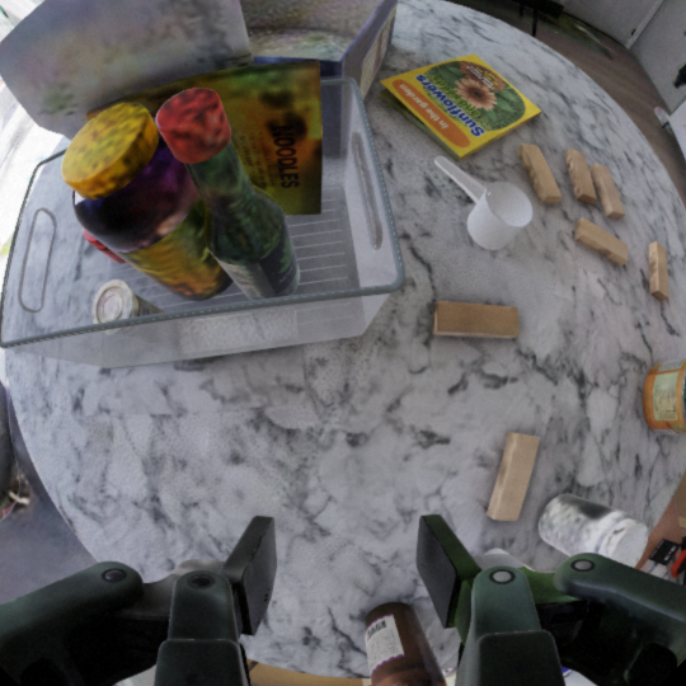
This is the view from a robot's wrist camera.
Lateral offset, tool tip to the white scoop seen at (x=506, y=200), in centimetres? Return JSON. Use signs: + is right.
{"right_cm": 15.1}

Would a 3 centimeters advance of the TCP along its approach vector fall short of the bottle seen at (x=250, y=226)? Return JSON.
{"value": true}

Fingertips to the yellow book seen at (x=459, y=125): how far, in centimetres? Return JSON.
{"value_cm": 38.3}

